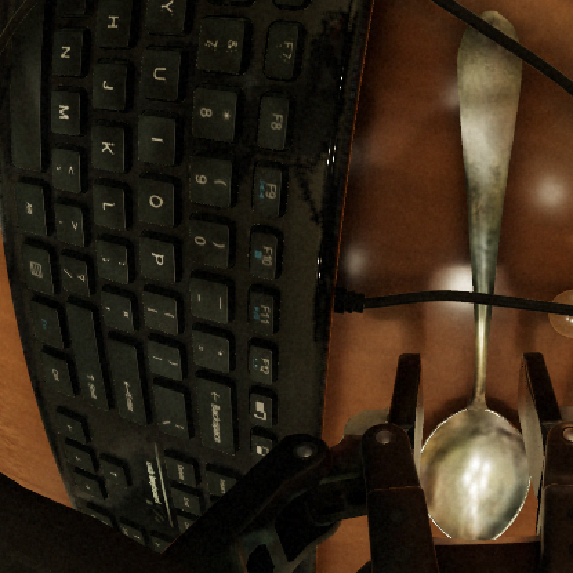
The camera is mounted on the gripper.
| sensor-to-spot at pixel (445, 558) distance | 9 centimeters |
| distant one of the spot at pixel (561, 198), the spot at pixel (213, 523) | the spot at pixel (561, 198) |
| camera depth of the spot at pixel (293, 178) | 15 centimeters |
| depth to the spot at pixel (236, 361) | 18 centimeters |
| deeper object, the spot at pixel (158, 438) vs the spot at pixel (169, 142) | the spot at pixel (158, 438) |
